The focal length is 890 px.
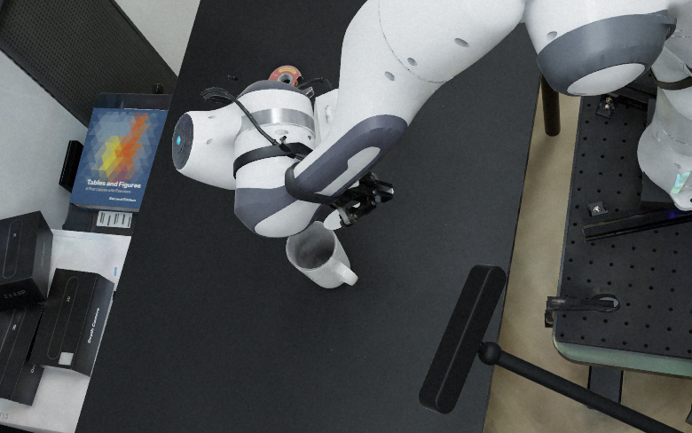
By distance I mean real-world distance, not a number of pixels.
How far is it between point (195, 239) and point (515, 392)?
0.925 meters

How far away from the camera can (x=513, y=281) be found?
2227mm

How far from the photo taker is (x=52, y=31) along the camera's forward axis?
1.995m

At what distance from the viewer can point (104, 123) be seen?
80.65 inches

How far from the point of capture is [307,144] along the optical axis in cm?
103.0

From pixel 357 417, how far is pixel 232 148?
569mm

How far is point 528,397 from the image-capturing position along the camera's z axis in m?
2.119

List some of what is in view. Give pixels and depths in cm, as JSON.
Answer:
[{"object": "white mug", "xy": [326, 251], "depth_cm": 154.5}, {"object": "black box", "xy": [16, 279], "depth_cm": 175.4}]

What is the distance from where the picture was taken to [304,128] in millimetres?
1036

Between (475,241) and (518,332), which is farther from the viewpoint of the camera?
(518,332)

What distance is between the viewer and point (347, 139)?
2.950 ft

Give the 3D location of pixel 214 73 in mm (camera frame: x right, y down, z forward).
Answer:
(-257, -280, 1745)

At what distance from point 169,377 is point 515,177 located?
68.6cm

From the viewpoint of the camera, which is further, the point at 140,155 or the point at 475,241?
the point at 140,155

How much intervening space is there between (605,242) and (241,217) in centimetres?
65.3

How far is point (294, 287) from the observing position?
1.545m

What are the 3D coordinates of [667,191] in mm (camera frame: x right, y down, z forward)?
(478, -37, 1353)

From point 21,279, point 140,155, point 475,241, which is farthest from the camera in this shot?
point 140,155
